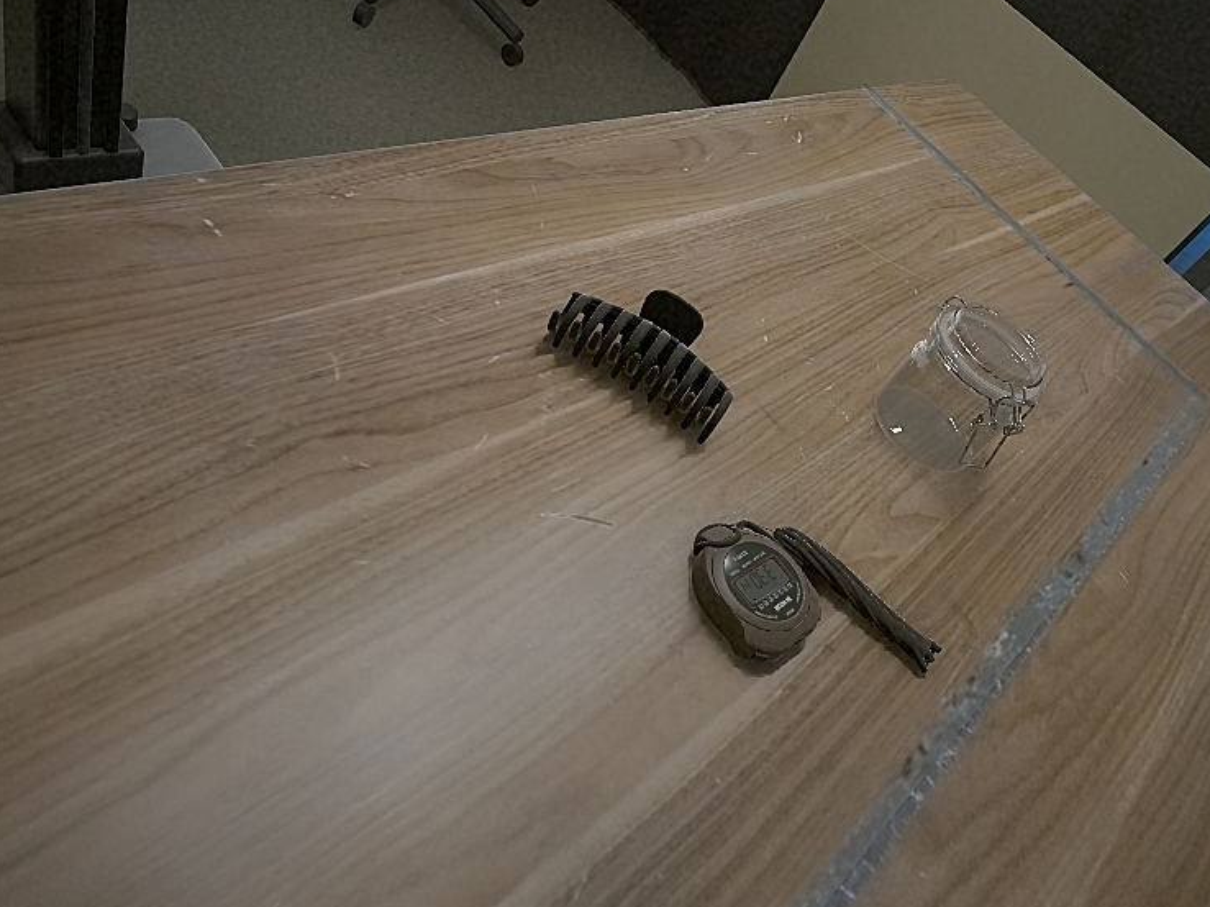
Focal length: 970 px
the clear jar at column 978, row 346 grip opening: 86 mm
